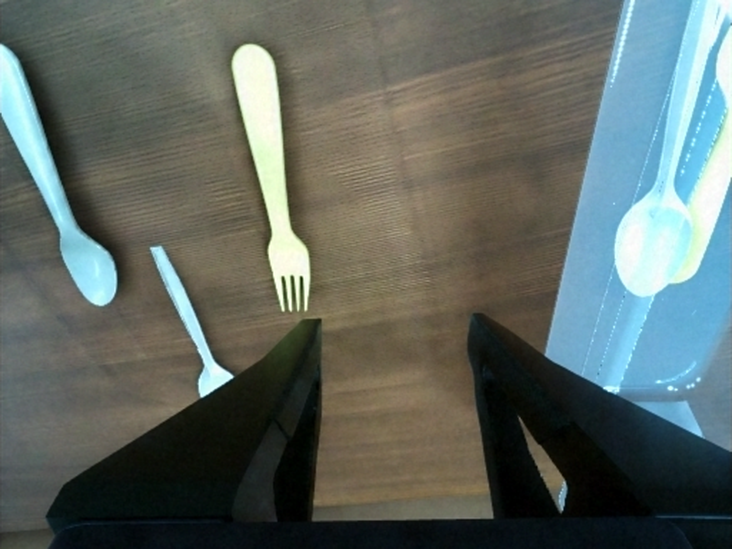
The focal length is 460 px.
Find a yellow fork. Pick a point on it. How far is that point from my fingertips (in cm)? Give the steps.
Where the fingertips would meet: pixel (393, 344), depth ~ 13.1 cm
Yellow fork: pixel (270, 165), depth ~ 24.8 cm
Ahead = object depth - fingertip depth = 24.8 - 13.1 = 11.7 cm
Right of the fingertips ~ -5.9 cm
Down from the fingertips ~ -7.9 cm
Total distance = sqrt(ahead**2 + right**2 + down**2) = sqrt(11.7**2 + (-5.9)**2 + (-7.9)**2) = 15.3 cm
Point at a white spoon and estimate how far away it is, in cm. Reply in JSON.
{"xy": [215, 378], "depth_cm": 36.2}
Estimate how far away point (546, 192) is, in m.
0.259
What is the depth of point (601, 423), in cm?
6.8
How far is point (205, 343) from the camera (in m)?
0.335
